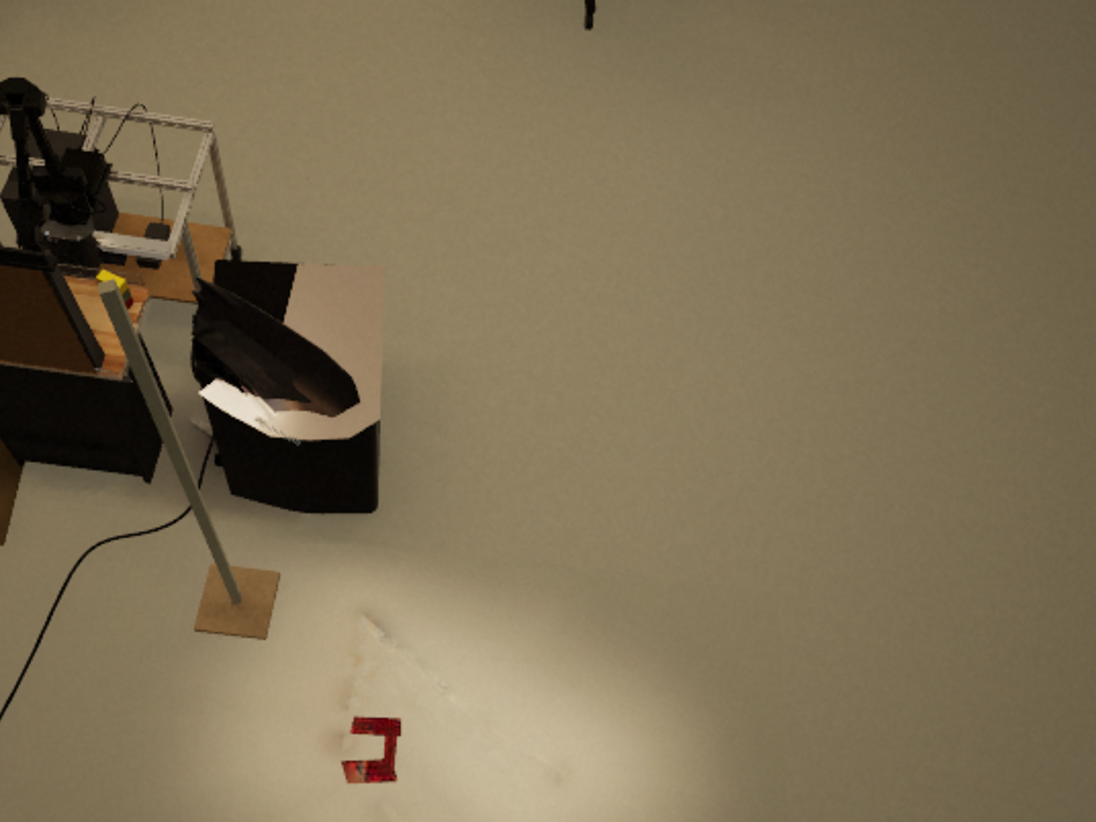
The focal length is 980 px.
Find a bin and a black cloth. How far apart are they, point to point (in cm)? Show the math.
Bin: at (301, 463), depth ≈ 240.8 cm
Black cloth: at (242, 330), depth ≈ 227.5 cm
Difference in the image plane ≈ 32.8 cm
Depth difference = 240.8 - 227.5 = 13.3 cm
Distance = √(difference in the image plane² + depth difference²) = √(32.8² + 13.3²) = 35.4 cm
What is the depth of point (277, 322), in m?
2.310
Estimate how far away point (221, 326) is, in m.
2.257
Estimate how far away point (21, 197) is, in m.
2.002
